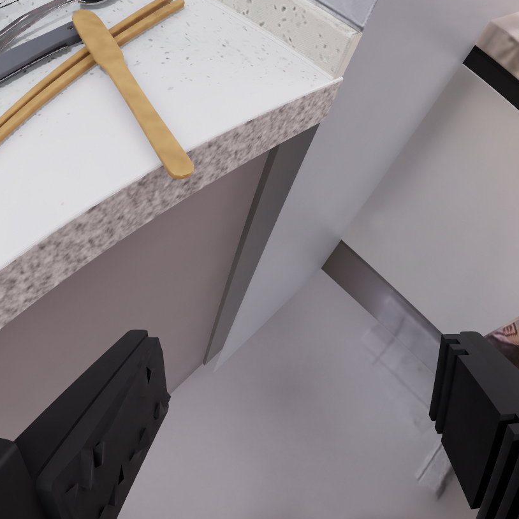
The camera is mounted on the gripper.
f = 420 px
The sideways and vertical offset from the gripper's axis to the grey utensil seen at x=48, y=46 is 162 mm to the left and 124 mm up.
Along the tool axis, the wooden spatula seen at x=86, y=28 sits beyond the tool tip by 194 mm.
The alignment correction needed for the wooden spatula seen at x=86, y=28 in the gripper's frame is 142 mm to the left and 137 mm up.
Depth-wise, along the approach, the wooden chopstick seen at x=49, y=90 lies in front of the fingers by 154 mm.
Measured left/right from the fingertips, the wooden chopstick seen at x=49, y=90 sits 145 mm to the left.
The TCP must translate sideways to align with the point at x=127, y=271, by 144 mm to the left.
Looking down the gripper's axis, the fingertips are behind the grey utensil seen at x=48, y=46 by 178 mm.
In the gripper's forward direction, the gap from the tips to the point at x=127, y=271 measures 253 mm.
